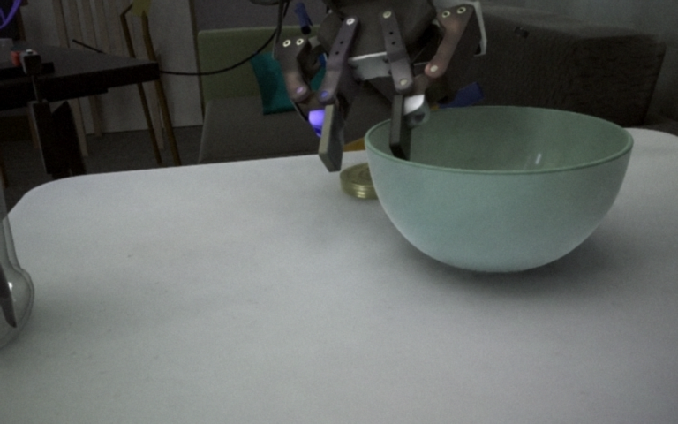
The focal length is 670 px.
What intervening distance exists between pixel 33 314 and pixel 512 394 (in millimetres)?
254

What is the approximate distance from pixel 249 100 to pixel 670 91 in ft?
4.50

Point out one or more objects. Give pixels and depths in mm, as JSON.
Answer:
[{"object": "green bowl", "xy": [468, 215], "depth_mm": 337}]

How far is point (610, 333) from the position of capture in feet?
1.06

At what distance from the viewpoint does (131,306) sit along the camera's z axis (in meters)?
0.37

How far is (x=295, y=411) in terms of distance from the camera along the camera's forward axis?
0.28 m

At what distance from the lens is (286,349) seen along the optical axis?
1.059 feet

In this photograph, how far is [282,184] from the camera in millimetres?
560

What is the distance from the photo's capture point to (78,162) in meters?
0.84

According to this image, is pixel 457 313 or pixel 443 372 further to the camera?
pixel 457 313

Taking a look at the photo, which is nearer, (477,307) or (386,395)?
(386,395)

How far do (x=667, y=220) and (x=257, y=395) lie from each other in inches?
12.17

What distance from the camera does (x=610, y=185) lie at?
34.4 centimetres

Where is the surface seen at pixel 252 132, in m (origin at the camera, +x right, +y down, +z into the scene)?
(-0.219, -0.203, 1.714)

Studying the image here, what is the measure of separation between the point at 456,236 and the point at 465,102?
209mm

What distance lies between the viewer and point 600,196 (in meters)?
0.34

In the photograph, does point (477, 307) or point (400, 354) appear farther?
point (477, 307)

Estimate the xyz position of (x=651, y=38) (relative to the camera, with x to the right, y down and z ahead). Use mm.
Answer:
(404, -224, 871)
